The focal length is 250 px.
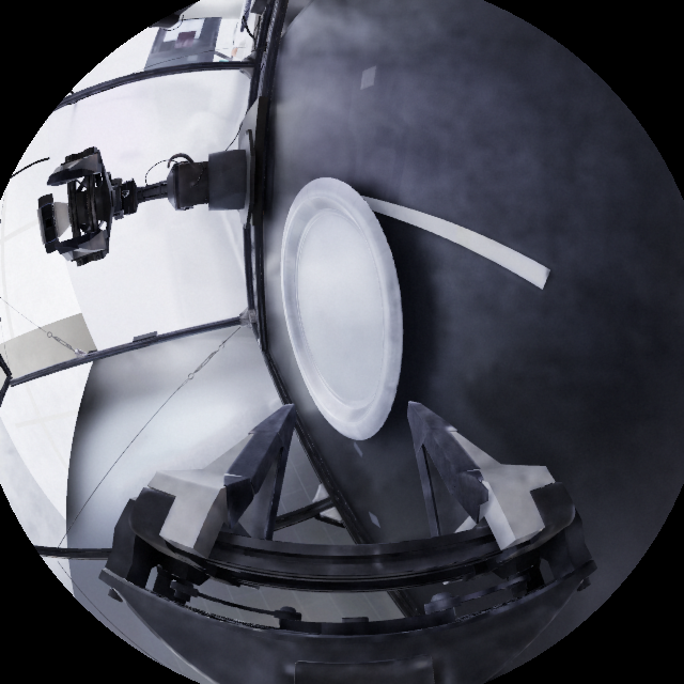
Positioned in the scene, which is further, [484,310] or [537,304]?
[484,310]

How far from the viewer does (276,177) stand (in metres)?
0.344

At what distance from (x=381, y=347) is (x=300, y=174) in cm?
23.1

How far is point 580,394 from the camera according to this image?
7.0 centimetres

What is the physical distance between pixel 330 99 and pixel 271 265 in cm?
32.6

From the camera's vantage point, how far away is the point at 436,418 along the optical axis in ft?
0.365

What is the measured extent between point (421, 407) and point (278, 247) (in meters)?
0.363

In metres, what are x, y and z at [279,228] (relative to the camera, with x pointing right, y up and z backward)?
(-0.100, 0.182, -0.371)

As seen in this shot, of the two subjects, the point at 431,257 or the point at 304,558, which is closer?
the point at 304,558

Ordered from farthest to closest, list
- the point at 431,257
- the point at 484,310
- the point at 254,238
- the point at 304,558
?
the point at 254,238 > the point at 431,257 > the point at 484,310 > the point at 304,558

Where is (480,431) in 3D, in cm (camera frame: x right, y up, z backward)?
(7.8, -5.0, -12.2)

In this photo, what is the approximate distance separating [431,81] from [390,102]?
38 millimetres

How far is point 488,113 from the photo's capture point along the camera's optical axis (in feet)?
0.226

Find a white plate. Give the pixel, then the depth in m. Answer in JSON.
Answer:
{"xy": [356, 314], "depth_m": 0.217}

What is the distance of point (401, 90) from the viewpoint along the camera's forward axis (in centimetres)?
10.2

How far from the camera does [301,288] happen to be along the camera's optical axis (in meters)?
0.326

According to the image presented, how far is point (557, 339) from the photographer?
0.255 ft

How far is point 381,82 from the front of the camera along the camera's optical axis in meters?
0.112
